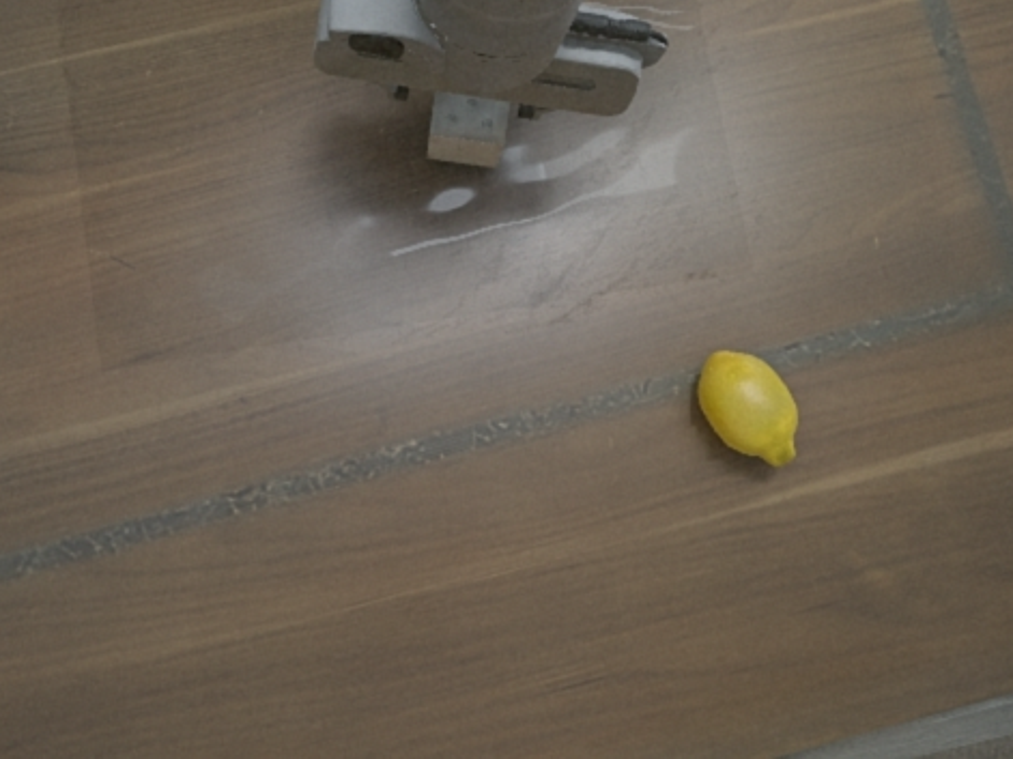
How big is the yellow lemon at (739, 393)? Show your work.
Physical span: about 8.7 cm
Edges: (710, 354), (789, 459)
Span in pixels = sqrt((789 - 710)^2 + (459 - 354)^2) = 131 px
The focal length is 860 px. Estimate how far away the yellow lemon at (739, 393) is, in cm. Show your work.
Depth = focal length * physical span / span in pixels = 860 * 8.7 / 131 = 57.1 cm
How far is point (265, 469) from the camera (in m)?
0.634
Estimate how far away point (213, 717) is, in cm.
61.3
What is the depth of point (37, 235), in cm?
65.5
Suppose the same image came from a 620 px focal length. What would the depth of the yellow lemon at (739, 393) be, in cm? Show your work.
Depth = focal length * physical span / span in pixels = 620 * 8.7 / 131 = 41.2 cm
